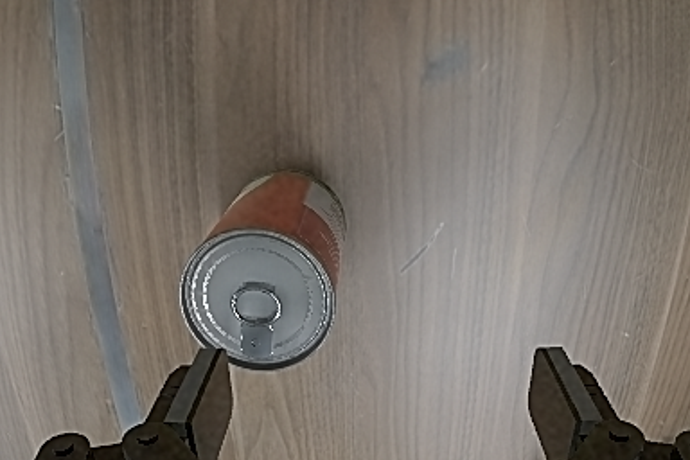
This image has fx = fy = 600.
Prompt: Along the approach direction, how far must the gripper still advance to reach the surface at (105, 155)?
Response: About 17.4cm.

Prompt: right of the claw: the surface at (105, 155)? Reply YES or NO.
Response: NO.

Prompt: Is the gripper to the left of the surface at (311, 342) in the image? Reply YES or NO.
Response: NO.

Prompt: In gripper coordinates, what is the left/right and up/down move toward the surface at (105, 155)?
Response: 15.6cm left, 3.0cm up.

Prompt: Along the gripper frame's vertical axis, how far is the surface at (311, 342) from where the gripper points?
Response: 3.5cm down.

